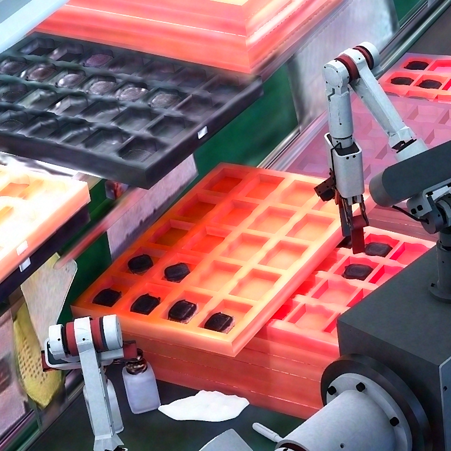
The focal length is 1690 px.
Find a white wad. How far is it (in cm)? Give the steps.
Position in the image: (202, 408)
Endpoints: (169, 403), (244, 407)
Apparent span = sqrt((244 - 169)**2 + (407 - 403)**2) = 75 px
Physical span ~ 13.3 cm
Depth = focal length * physical span / apparent span = 1690 * 13.3 / 75 = 299.7 cm
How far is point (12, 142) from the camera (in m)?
2.753
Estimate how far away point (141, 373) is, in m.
2.927
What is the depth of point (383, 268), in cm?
293.0
